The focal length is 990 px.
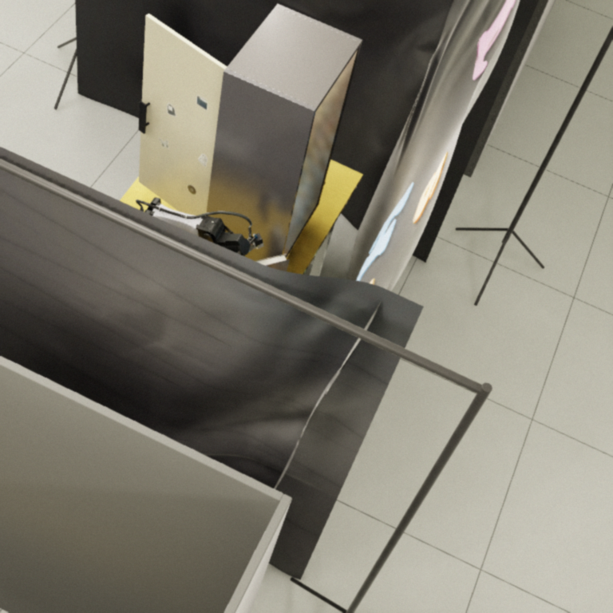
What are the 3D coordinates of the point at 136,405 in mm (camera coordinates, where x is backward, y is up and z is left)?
(-3155, -317, 544)

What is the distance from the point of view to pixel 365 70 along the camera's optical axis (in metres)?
4.346

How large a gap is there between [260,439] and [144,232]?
1.061m

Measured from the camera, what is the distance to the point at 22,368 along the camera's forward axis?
2.157 metres

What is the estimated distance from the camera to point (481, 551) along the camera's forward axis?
4104mm

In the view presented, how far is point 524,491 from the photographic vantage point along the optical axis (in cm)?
430.2

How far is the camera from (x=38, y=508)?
271.1 cm

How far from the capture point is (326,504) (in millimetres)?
3359

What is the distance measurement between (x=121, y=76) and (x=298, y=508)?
8.591ft

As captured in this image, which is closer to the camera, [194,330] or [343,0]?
[194,330]

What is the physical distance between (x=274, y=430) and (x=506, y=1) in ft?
5.433

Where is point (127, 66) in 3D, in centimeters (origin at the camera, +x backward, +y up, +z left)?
(-496.8, 120.6, 90.1)

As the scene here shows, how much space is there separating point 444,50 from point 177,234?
188.8 centimetres

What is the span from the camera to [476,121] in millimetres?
4202

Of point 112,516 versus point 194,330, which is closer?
point 112,516

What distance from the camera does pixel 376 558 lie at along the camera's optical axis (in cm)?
400.9

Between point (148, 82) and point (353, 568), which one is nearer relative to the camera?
point (148, 82)
